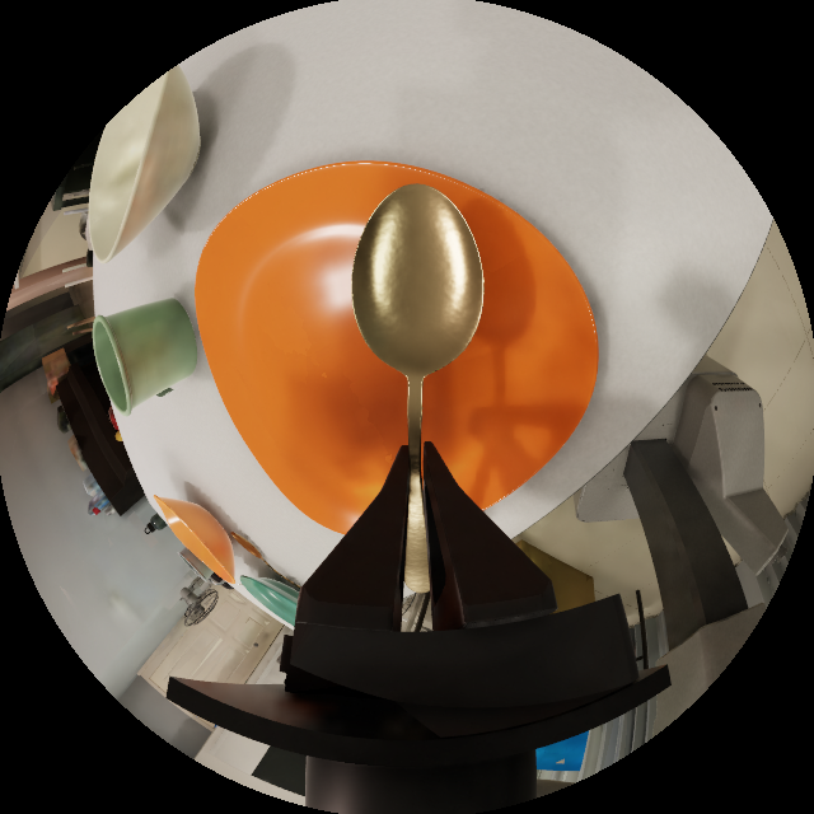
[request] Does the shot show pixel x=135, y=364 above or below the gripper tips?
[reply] above
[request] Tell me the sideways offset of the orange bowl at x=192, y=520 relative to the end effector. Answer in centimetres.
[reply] left 32.4 cm
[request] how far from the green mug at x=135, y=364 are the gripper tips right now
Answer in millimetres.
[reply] 208 mm
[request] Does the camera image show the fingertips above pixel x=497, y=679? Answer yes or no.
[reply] yes
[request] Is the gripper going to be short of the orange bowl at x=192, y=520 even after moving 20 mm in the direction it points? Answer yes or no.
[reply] yes
